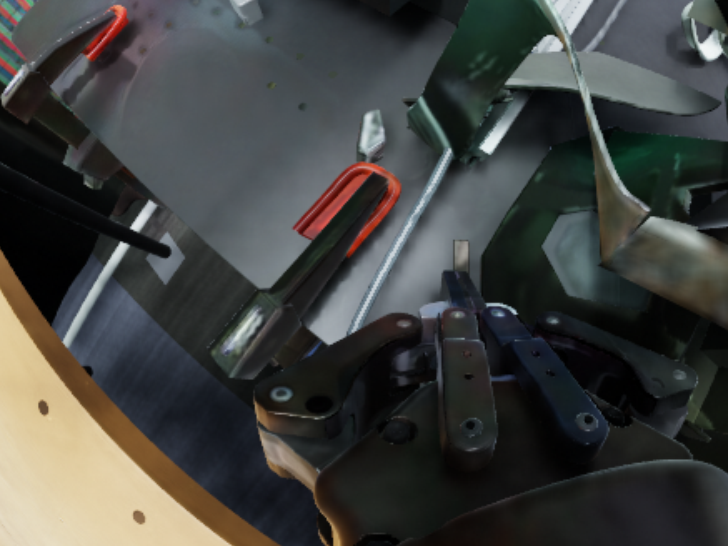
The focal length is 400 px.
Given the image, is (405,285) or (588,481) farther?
(405,285)

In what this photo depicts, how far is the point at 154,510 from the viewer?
0.519 ft

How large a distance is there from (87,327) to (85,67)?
110.3 cm

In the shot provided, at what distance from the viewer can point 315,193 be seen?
197 mm

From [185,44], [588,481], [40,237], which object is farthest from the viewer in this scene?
[40,237]

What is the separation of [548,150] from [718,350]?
0.15 metres

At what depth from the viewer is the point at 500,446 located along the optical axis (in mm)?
78

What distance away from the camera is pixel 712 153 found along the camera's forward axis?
0.419 ft

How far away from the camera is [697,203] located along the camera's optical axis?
18.5cm

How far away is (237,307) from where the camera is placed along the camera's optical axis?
1039 mm

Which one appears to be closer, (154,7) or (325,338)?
(325,338)

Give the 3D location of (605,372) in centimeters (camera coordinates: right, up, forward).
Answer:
(7.2, -3.1, 10.2)

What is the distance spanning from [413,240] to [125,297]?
1.14m

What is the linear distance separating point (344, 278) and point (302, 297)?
0.129 ft

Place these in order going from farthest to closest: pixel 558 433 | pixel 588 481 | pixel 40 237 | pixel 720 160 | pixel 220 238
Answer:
pixel 40 237
pixel 220 238
pixel 720 160
pixel 558 433
pixel 588 481

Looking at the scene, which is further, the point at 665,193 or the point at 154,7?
the point at 154,7

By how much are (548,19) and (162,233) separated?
117.8cm

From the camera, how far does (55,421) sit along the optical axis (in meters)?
0.17

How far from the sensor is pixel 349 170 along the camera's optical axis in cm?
17.3

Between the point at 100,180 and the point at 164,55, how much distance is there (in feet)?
0.45

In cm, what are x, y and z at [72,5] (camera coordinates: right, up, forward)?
(-26.3, 23.1, 23.2)

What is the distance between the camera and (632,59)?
0.21m

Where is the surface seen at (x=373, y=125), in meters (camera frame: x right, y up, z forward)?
(0.005, 0.070, 0.181)
